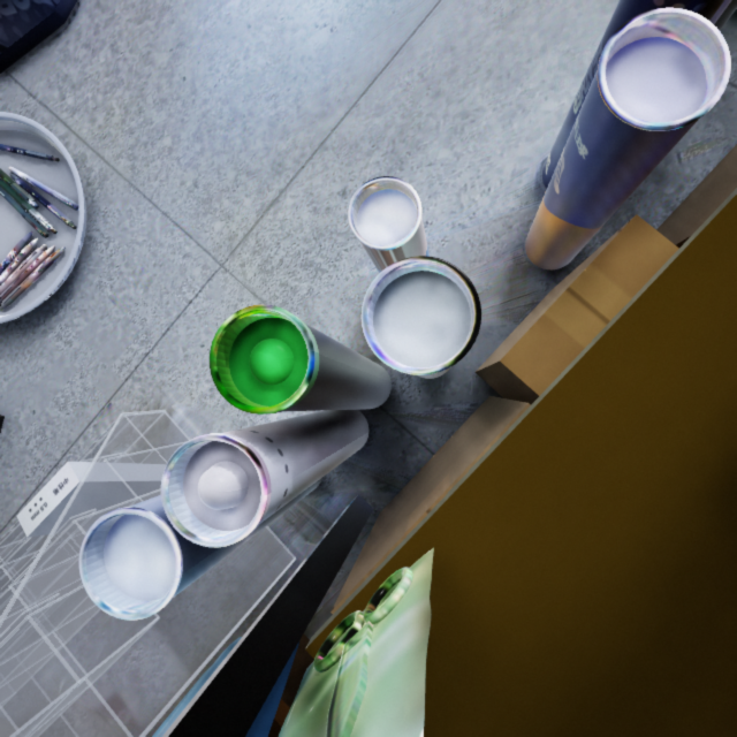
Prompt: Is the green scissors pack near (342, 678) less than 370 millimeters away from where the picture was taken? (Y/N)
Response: Y

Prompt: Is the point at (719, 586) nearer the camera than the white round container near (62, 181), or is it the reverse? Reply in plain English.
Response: The closer one is the point at (719, 586).

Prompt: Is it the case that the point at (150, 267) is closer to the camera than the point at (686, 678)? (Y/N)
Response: N

